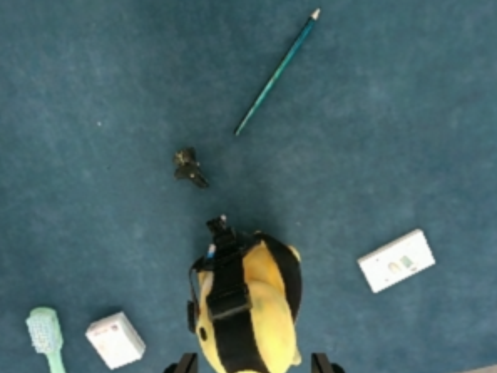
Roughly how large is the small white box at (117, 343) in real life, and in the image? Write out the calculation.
True size ≈ 7.6 cm
Edge pixels: (101, 319), (130, 361)
Size in the image = √((130 − 101)² + (361 − 319)²) = 51 px
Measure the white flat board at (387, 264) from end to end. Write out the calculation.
True size ≈ 10.2 cm
Edge pixels: (364, 276), (428, 244)
Size in the image = √((428 − 364)² + (276 − 244)²) = 72 px
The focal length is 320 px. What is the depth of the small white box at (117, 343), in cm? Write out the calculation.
Depth = focal length × true size ÷ size in the image = 320 × 7.6 ÷ 51 = 47.7 cm
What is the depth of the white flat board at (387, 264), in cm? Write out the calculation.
Depth = focal length × true size ÷ size in the image = 320 × 10.2 ÷ 72 = 45.3 cm
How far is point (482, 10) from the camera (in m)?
0.37
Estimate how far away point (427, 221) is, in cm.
45.8
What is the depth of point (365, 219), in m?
0.45
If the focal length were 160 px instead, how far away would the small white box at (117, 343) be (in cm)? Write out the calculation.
Depth = focal length × true size ÷ size in the image = 160 × 7.6 ÷ 51 = 23.8 cm
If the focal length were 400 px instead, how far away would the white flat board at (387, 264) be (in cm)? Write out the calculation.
Depth = focal length × true size ÷ size in the image = 400 × 10.2 ÷ 72 = 56.7 cm
